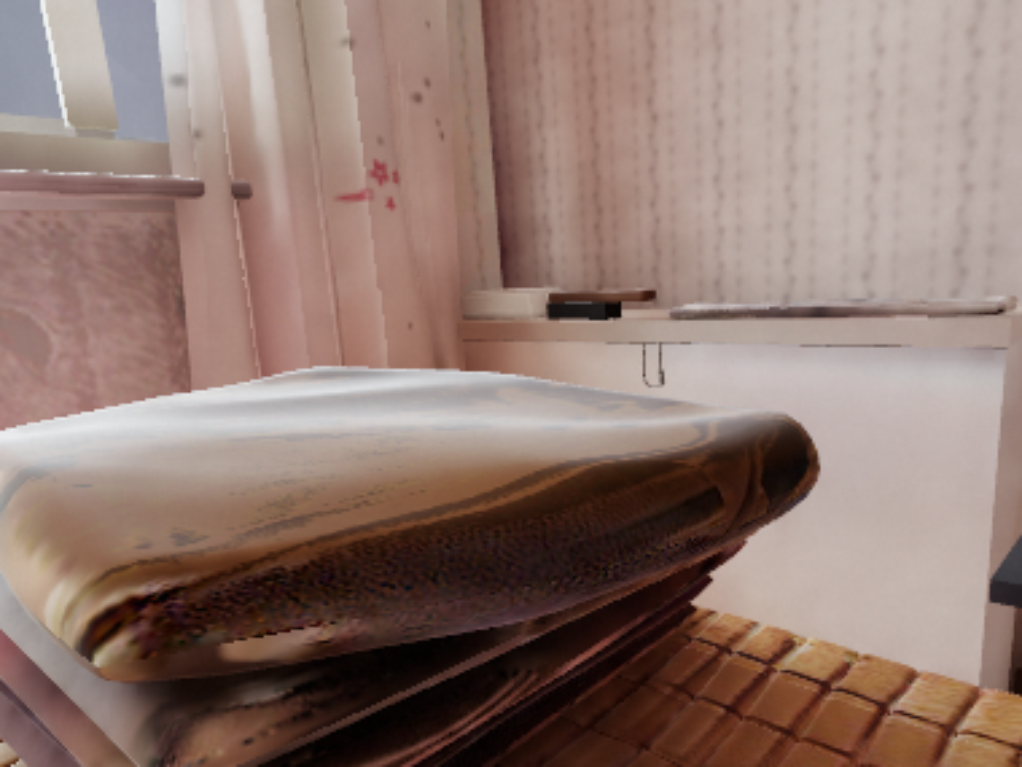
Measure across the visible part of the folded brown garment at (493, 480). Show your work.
True size ≈ 22.5 cm
Edge pixels: (0, 570), (803, 425)
Size in the image = √((803 − 0)² + (570 − 425)²) = 816 px
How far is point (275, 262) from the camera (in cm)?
111.1
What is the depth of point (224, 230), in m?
1.079
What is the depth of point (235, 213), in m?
1.098
